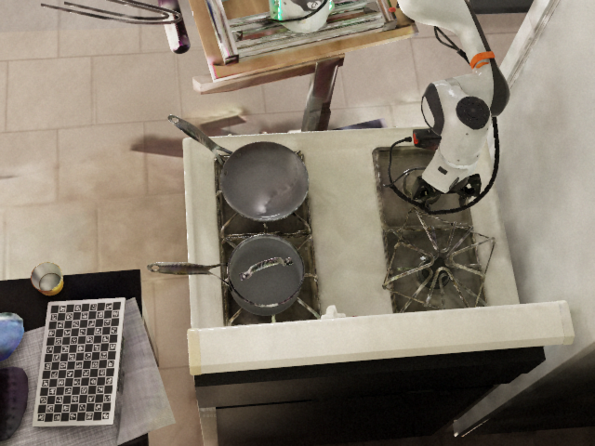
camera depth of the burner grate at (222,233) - 2.05 m
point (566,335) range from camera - 1.74 m
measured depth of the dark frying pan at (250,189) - 2.07 m
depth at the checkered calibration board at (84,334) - 2.08 m
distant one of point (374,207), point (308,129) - Point (308,129)
